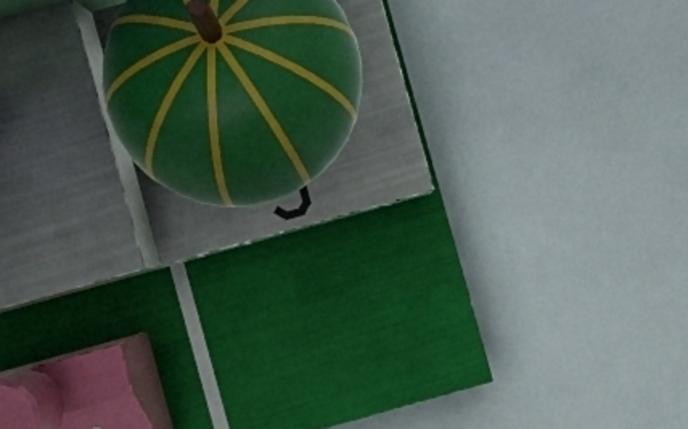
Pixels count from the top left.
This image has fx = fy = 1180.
Prompt: camera to the pink name block @ <79, 418> distance pls
I need it in cm. Round it. Format: JSON
Response: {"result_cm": 23}

Prompt: Seen from the camera, which is farther off, the spot at <102, 349> or the gooseberry @ <190, 108>? Format: JSON
Response: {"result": "spot at <102, 349>"}

Prompt: How far away from the viewer does the spot at <249, 375> sit? I need it in cm. Round it. Format: JSON
Response: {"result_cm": 25}

Prompt: Judging from the image, how far is the pink name block @ <79, 418> from the gooseberry @ <190, 108>? I need it in cm. Round it. Format: JSON
Response: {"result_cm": 9}

Prompt: Which is more close to camera, the spot at <450, 253> or the spot at <224, 69>? Format: JSON
Response: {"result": "spot at <224, 69>"}

Prompt: What's the distance from my viewpoint to the spot at <201, 84>? I need it in cm. Round it. Format: JSON
Response: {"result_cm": 16}

Prompt: Measure the spot at <102, 349> to the spot at <450, 253>, straight line. I need it in cm. Round it. Format: JSON
Response: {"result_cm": 7}

